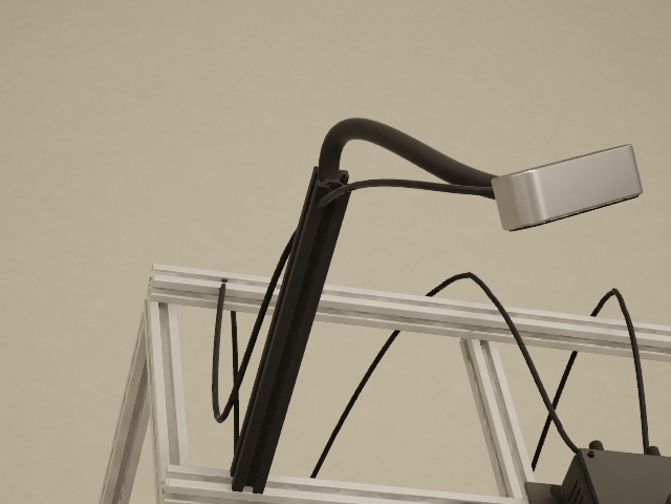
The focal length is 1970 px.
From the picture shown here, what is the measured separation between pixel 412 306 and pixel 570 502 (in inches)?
9.44

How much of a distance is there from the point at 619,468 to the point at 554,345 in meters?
0.23

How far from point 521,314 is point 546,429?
0.17 metres

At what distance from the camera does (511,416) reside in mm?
1385

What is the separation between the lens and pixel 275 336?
1.16m

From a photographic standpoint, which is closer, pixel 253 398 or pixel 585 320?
pixel 253 398

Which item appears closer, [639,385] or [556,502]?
[556,502]

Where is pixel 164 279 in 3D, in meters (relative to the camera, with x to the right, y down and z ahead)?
(-0.121, 0.020, 1.384)

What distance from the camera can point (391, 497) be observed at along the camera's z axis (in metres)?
1.26

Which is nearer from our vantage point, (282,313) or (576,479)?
(282,313)

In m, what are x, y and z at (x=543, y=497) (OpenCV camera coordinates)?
(0.136, 0.160, 1.281)

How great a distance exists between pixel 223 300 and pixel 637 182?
19.60 inches

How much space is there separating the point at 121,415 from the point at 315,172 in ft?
1.41

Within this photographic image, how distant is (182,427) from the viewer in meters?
1.29

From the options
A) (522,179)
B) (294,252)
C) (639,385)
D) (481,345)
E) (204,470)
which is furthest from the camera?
(481,345)

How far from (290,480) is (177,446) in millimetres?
86

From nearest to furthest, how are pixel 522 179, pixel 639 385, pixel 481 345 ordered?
pixel 522 179 < pixel 639 385 < pixel 481 345

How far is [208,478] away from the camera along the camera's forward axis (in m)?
1.24

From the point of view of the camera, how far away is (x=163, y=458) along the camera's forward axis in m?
1.26

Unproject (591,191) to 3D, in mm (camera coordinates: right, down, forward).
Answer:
(119, -28, 910)

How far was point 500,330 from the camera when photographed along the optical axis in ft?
4.77

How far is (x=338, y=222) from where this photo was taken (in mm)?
1110

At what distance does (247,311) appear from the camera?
4.621ft
